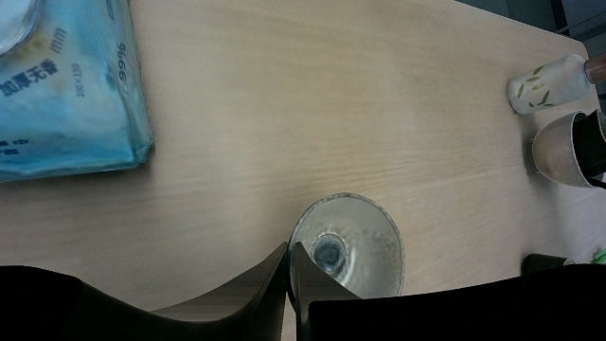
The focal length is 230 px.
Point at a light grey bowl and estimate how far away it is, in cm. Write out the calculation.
Position in the image: (559, 164)
Edge pixels: (554, 119), (565, 184)
Span in pixels = sqrt((565 - 554)^2 + (184 - 119)^2) = 66 px
Actual span: about 10.0 cm
Distance from the camera = focal length * actual span / span in pixels = 230 * 10.0 / 66 = 34.8 cm
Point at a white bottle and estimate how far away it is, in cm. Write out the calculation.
Position in the image: (550, 90)
Edge pixels: (542, 64), (554, 106)
Span in pixels = sqrt((554 - 542)^2 + (106 - 64)^2) = 44 px
Actual span: about 6.7 cm
Distance from the camera = focal length * actual span / span in pixels = 230 * 6.7 / 44 = 35.0 cm
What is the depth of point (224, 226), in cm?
17.1
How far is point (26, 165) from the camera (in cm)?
11.2
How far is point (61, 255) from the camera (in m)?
0.13
